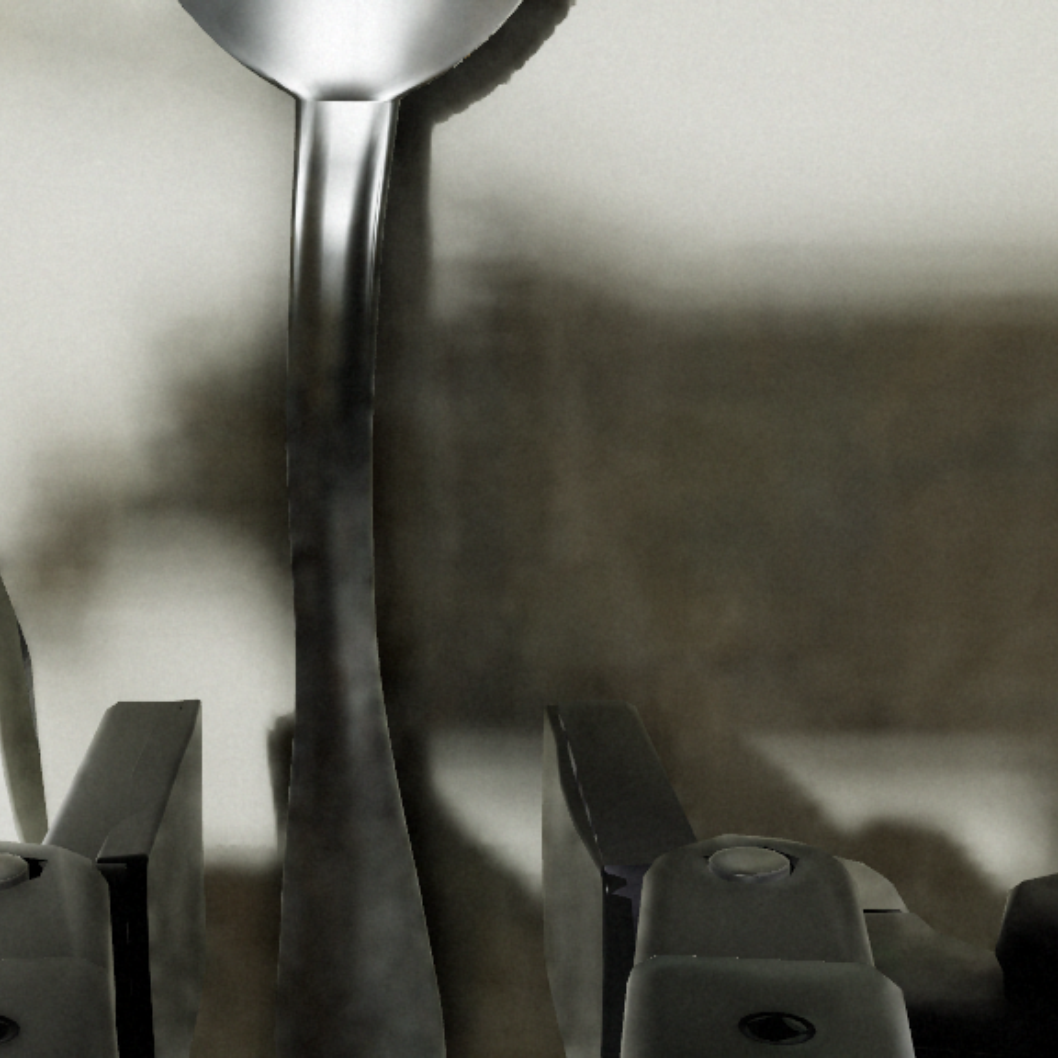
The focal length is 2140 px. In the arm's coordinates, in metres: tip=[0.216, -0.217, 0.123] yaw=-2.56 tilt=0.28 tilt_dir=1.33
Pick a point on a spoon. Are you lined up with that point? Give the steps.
Spoon: at (357, 961)
Where the gripper would land: (435, 674)
Gap right in the picture ~ -0.005 m
Gap up in the picture ~ -0.026 m
Picture right, in the arm's axes = (cos(yaw), sin(yaw)) = (cos(-2.56), sin(-2.56)) = (-0.836, -0.549)
Picture up, in the arm's axes = (-sin(yaw), cos(yaw)) = (0.549, -0.836)
Move = gap right * picture right + gap up * picture up = -0.005 * (-0.836, -0.549) + (-0.026) * (0.549, -0.836) = (-0.010, 0.024) m
Goal = tip + move = (0.216, -0.217) + (-0.010, 0.024) = (0.206, -0.193) m
Distance to move = sqrt((-0.010)**2 + 0.024**2) = 0.026 m
Lined up (within 0.02 m)? 0.026 >= 0.02, so no
